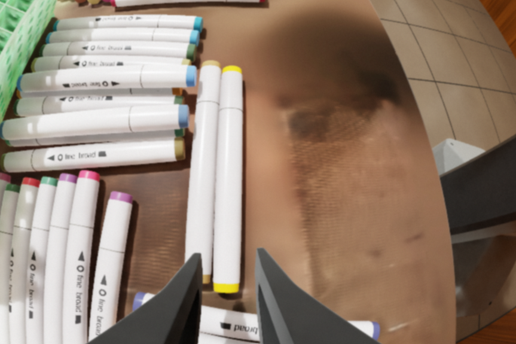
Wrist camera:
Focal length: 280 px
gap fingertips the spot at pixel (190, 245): 5 centimeters.
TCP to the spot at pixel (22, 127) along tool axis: 7 centimeters.
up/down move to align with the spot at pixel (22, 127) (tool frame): 4 centimeters up.
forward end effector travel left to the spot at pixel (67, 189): 6 centimeters.
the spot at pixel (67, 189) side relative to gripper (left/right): Left.
